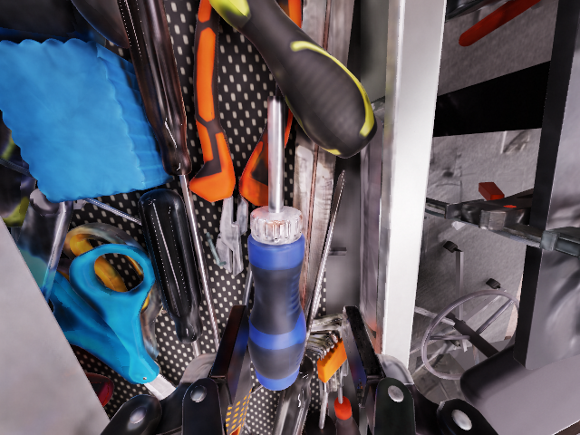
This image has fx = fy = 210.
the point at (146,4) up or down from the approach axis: up
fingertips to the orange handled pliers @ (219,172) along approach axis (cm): 2.8
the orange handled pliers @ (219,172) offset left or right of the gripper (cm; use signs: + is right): -4.2
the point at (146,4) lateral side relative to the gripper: left
